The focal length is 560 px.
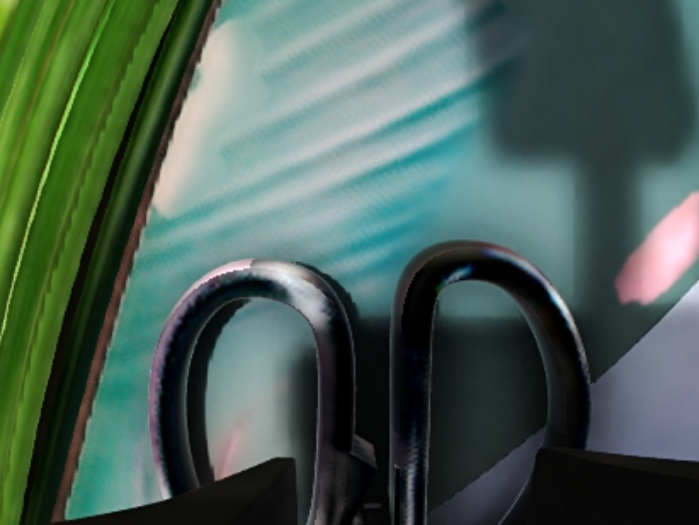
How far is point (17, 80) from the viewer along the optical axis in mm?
88

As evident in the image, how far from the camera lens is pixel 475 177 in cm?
10.5

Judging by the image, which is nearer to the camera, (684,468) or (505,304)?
(684,468)

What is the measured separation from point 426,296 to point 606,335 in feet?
0.15

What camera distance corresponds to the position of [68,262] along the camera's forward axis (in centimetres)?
9.4

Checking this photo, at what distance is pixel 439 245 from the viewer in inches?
3.84

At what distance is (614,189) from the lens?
10.7 centimetres

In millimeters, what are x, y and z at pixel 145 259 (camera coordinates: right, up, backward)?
(-40, 0, -105)

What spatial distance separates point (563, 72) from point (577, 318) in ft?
0.17

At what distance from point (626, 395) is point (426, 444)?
0.05 meters

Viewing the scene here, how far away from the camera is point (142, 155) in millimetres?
96

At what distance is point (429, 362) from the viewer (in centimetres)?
9.7

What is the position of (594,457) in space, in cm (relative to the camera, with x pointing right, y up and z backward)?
(2.7, -2.2, -5.6)

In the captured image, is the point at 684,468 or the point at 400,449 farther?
the point at 400,449

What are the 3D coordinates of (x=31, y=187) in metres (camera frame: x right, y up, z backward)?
(-0.057, 0.012, -0.090)

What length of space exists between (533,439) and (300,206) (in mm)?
69

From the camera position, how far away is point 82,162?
0.293 feet

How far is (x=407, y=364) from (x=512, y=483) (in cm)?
4.4

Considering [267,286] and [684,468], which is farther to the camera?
[267,286]

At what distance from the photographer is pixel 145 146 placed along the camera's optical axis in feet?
0.32

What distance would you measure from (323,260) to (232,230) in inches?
0.72
